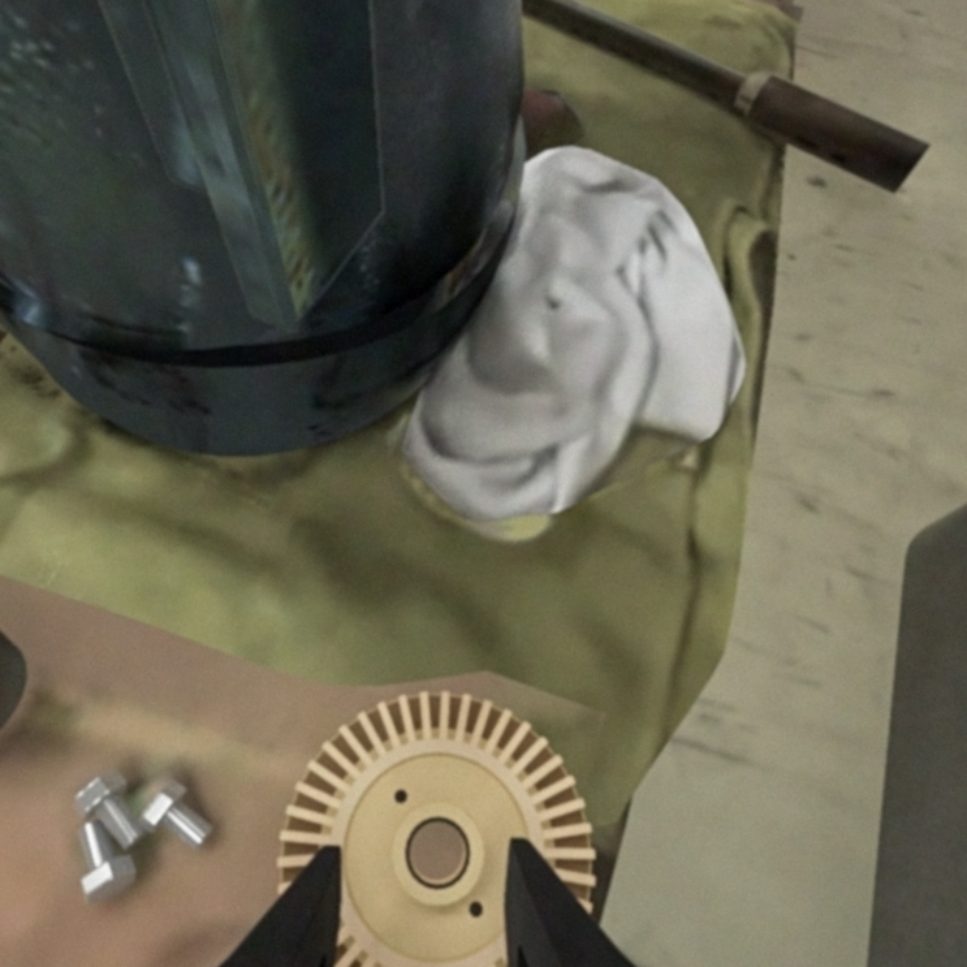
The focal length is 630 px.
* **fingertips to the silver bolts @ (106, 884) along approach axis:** 0.8 cm
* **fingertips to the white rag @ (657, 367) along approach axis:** 6.0 cm
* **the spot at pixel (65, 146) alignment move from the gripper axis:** 4.9 cm left / 10.9 cm up
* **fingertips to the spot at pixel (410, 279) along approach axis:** 4.8 cm
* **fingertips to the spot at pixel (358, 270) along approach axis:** 3.9 cm
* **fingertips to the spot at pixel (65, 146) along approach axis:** 1.6 cm
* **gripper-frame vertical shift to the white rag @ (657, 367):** 7.9 cm up
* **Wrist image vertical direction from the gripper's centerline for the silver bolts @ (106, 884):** down
